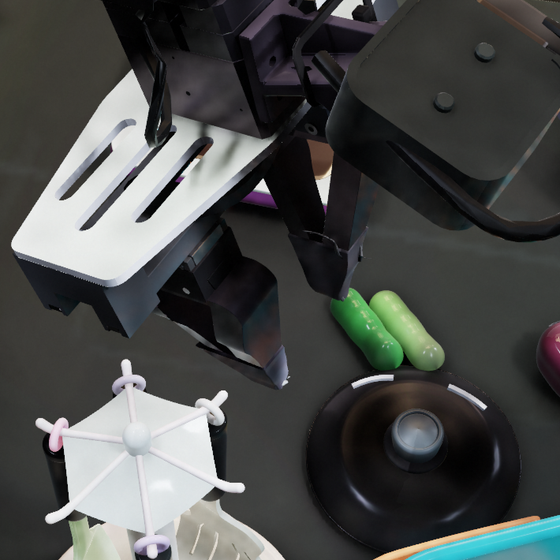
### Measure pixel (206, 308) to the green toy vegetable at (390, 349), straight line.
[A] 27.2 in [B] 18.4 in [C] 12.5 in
[C] 12.5 in

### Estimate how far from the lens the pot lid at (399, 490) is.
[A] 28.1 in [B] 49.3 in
[A] 28.1 in

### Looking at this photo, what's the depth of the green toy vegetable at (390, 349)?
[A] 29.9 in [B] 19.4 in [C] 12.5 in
[A] 29.9 in

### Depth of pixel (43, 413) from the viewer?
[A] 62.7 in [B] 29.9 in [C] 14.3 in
[B] 29.9 in

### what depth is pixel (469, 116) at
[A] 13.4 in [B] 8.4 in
[A] 13.4 in

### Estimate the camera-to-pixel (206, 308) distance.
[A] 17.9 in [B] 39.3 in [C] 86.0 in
[A] 17.9 in

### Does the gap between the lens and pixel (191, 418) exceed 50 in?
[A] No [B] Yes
[A] No

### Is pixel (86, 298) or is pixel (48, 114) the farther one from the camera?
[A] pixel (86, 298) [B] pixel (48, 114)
[B] pixel (48, 114)

